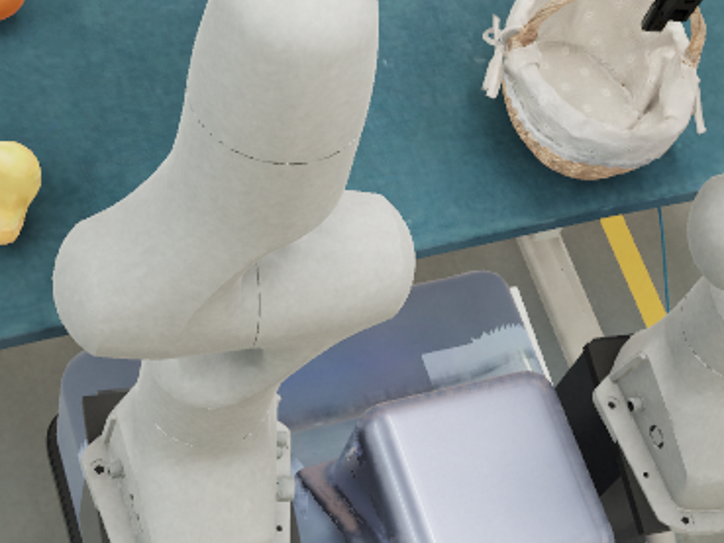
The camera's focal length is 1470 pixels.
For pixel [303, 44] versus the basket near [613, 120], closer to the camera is pixel [303, 44].
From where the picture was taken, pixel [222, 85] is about 0.84m away.
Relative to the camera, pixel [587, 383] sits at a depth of 1.52m.
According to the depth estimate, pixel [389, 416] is 1.37m from the camera.
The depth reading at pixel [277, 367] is 1.09m.
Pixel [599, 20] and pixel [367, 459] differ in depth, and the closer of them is pixel [367, 459].
